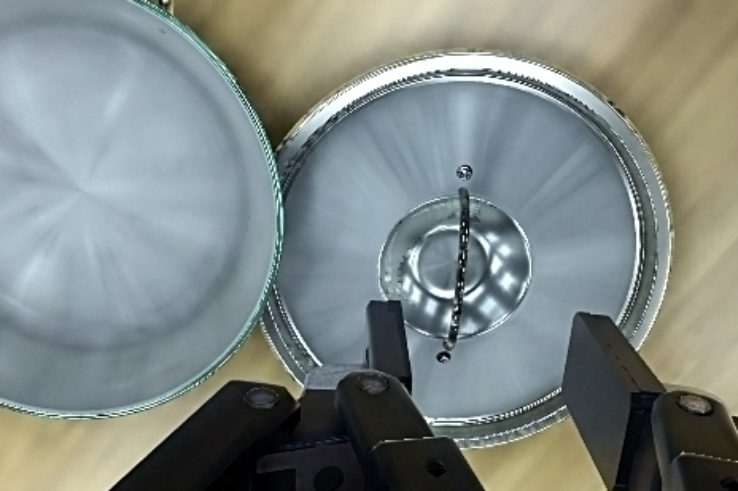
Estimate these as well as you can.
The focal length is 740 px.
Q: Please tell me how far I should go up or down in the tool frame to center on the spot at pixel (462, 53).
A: Up by 2.4 inches.
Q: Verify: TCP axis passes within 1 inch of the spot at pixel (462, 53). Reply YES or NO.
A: NO.
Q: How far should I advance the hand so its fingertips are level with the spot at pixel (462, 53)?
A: About 1.8 inches.
